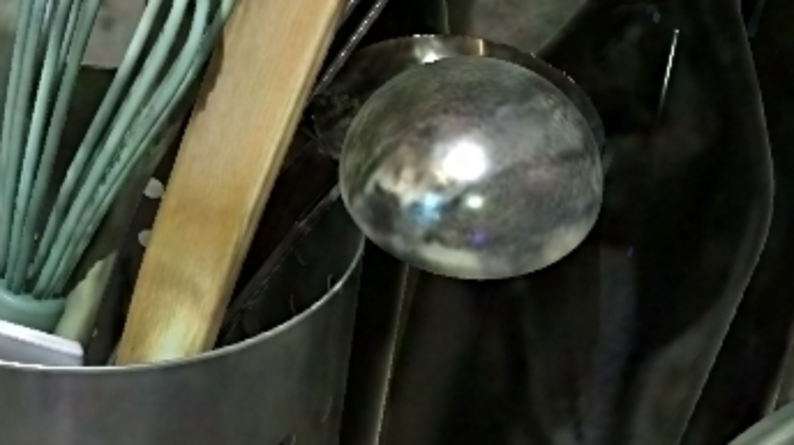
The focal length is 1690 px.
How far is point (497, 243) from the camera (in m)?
0.346
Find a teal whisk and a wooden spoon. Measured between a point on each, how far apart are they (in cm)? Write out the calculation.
Teal whisk: at (42, 277), depth ≈ 38.8 cm
Wooden spoon: at (167, 314), depth ≈ 37.7 cm
Gap across the image ≈ 3.1 cm
Depth gap = 38.8 - 37.7 = 1.1 cm
Distance = sqrt(gap across the image^2 + depth gap^2) = sqrt(3.1^2 + 1.1^2) = 3.3 cm
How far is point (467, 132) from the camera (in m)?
0.347
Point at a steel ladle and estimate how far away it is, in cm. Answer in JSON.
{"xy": [423, 160], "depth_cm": 34.6}
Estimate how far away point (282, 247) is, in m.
0.375
